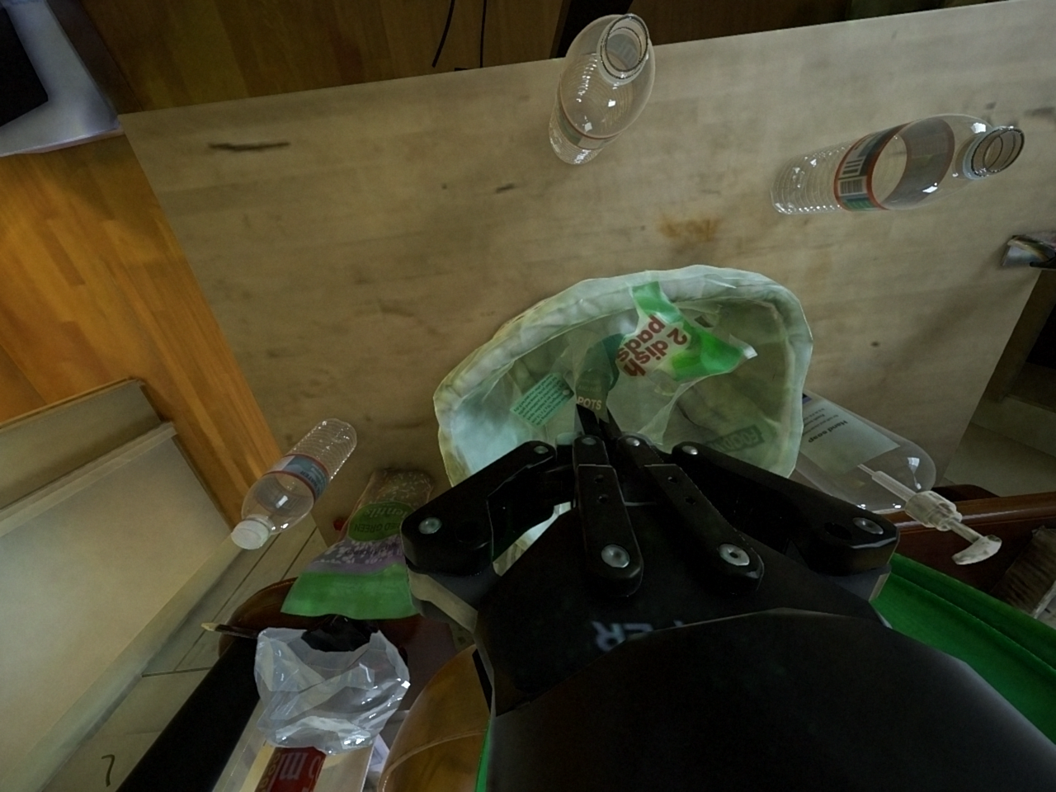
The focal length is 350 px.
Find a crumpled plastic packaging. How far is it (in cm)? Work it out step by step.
Pixel: (637, 372)
Opposite edges: (560, 322), (672, 412)
Size in pixels = √((672 - 560)² + (412 - 322)²) = 144 px
Actual size ≈ 7.7 cm
Depth = focal length · actual size / size in pixels = 350 · 7.7 / 144 = 18.7 cm
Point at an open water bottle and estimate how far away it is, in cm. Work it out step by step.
Pixel: (617, 96)
Opposite edges: (559, 76), (647, 101)
Size in pixels = √((647 - 559)² + (101 - 76)²) = 91 px
Actual size ≈ 6.1 cm
Depth = focal length · actual size / size in pixels = 350 · 6.1 / 91 = 23.5 cm
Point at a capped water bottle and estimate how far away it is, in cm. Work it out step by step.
Pixel: (335, 443)
Opposite edges: (259, 518), (353, 429)
Size in pixels = √((353 - 259)² + (518 - 429)²) = 129 px
Actual size ≈ 16.2 cm
Depth = focal length · actual size / size in pixels = 350 · 16.2 / 129 = 44.0 cm
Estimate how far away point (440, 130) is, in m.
0.364
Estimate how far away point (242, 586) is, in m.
0.637
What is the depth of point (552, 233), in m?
0.409
